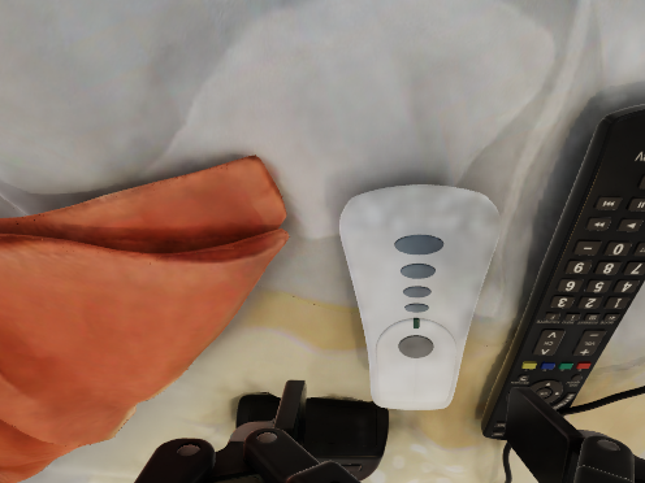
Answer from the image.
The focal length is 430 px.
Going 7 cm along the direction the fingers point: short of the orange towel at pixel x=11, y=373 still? nope
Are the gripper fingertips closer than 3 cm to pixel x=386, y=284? nope
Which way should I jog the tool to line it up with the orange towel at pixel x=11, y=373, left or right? left
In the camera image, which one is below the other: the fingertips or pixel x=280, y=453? pixel x=280, y=453
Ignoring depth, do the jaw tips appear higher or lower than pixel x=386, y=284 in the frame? lower
